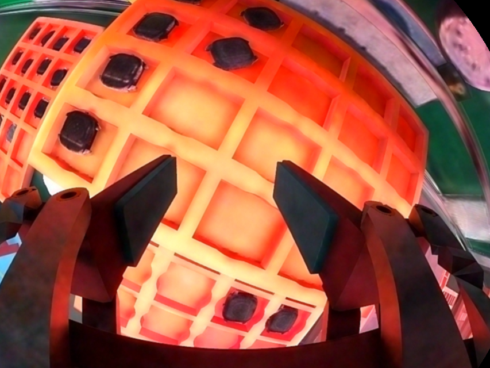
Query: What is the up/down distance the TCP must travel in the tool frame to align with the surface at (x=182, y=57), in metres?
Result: 0.093 up
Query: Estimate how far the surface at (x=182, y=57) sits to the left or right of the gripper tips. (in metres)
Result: 0.044 to the left
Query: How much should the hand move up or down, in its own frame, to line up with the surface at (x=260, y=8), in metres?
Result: 0.187 up
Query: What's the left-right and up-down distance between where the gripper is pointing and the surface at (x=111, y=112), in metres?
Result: 0.110 to the left, then 0.041 up
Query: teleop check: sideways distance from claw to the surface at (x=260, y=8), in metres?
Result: 0.045 to the right
